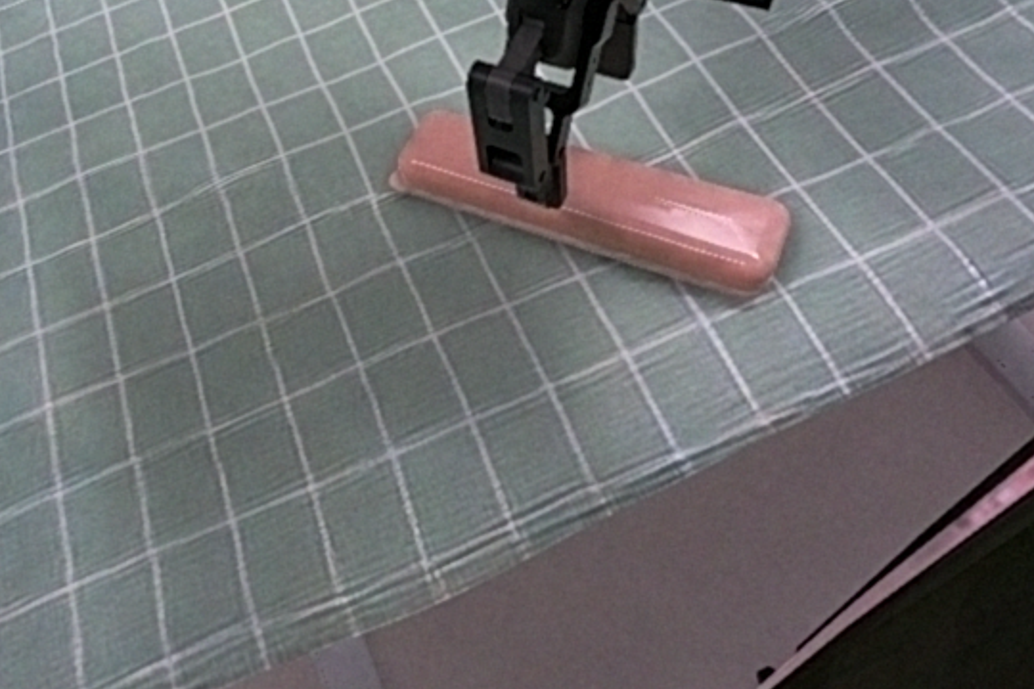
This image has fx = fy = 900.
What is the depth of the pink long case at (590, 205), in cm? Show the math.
Physical size ~ 4.4 cm
Edges: (580, 240), (605, 155)
Size in the image = sqrt((605 - 580)**2 + (240 - 155)**2) = 89 px
Depth = focal length * physical size / size in the image = 900 * 4.4 / 89 = 44.5 cm
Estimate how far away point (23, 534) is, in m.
0.42
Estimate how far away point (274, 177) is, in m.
0.51
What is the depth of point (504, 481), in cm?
39.2
